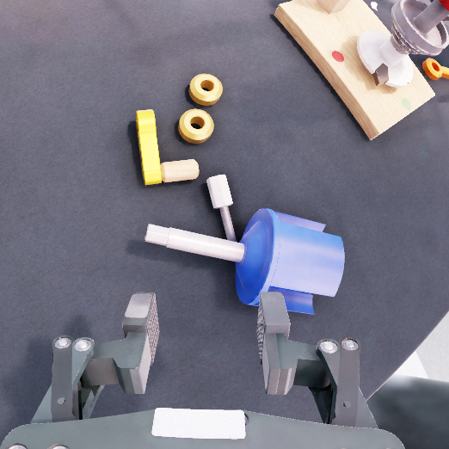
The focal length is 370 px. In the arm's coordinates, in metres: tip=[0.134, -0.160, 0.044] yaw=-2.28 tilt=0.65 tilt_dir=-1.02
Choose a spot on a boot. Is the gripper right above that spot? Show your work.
Boot: at (412, 6)
Spot straight below the gripper: (171, 305)
Offset right in the picture: about 0.183 m
Offset up in the picture: about 0.241 m
Picture right, in the arm's axes = (cos(yaw), sin(yaw)) = (cos(-2.28), sin(-2.28)) = (-0.651, -0.759)
Picture up, in the arm's axes = (-sin(yaw), cos(yaw)) = (0.759, -0.651)
Move = offset right * picture right + offset up * picture up = 0.183 * (-0.651, -0.759) + 0.241 * (0.759, -0.651) = (0.064, -0.296) m
Goal = tip + move = (0.134, -0.160) + (0.064, -0.296) = (0.198, -0.456) m
Distance to move = sqrt(0.064^2 + (-0.296)^2) = 0.303 m
Lined up (within 0.02 m)? 0.303 >= 0.02, so no
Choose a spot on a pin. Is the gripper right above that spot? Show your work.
Pin: at (219, 199)
Spot straight below the gripper: (171, 305)
Offset right in the picture: about 0.030 m
Offset up in the picture: about 0.072 m
Picture right, in the arm's axes = (cos(yaw), sin(yaw)) = (cos(-2.28), sin(-2.28)) = (-0.651, -0.759)
Picture up, in the arm's axes = (-sin(yaw), cos(yaw)) = (0.759, -0.651)
Move = offset right * picture right + offset up * picture up = 0.030 * (-0.651, -0.759) + 0.072 * (0.759, -0.651) = (0.035, -0.070) m
Goal = tip + move = (0.134, -0.160) + (0.035, -0.070) = (0.169, -0.230) m
Distance to move = sqrt(0.035^2 + (-0.070)^2) = 0.078 m
Lined up (within 0.02 m)? 0.078 >= 0.02, so no
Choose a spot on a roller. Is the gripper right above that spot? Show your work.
Roller: at (204, 78)
Spot straight below the gripper: (171, 305)
Offset right in the picture: about 0.018 m
Offset up in the picture: about 0.168 m
Picture right, in the arm's axes = (cos(yaw), sin(yaw)) = (cos(-2.28), sin(-2.28)) = (-0.651, -0.759)
Picture up, in the arm's axes = (-sin(yaw), cos(yaw)) = (0.759, -0.651)
Move = offset right * picture right + offset up * picture up = 0.018 * (-0.651, -0.759) + 0.168 * (0.759, -0.651) = (0.116, -0.123) m
Goal = tip + move = (0.134, -0.160) + (0.116, -0.123) = (0.250, -0.283) m
Distance to move = sqrt(0.116^2 + (-0.123)^2) = 0.169 m
Lined up (within 0.02 m)? 0.169 >= 0.02, so no
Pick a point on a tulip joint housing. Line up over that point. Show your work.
Tulip joint housing: at (273, 236)
Spot straight below the gripper: (171, 305)
Offset right in the picture: about 0.051 m
Offset up in the picture: about 0.041 m
Picture right, in the arm's axes = (cos(yaw), sin(yaw)) = (cos(-2.28), sin(-2.28)) = (-0.651, -0.759)
Picture up, in the arm's axes = (-sin(yaw), cos(yaw)) = (0.759, -0.651)
Move = offset right * picture right + offset up * picture up = 0.051 * (-0.651, -0.759) + 0.041 * (0.759, -0.651) = (-0.002, -0.065) m
Goal = tip + move = (0.134, -0.160) + (-0.002, -0.065) = (0.132, -0.225) m
Distance to move = sqrt((-0.002)^2 + (-0.065)^2) = 0.065 m
Already lined up (within 0.02 m)? 0.065 >= 0.02, so no
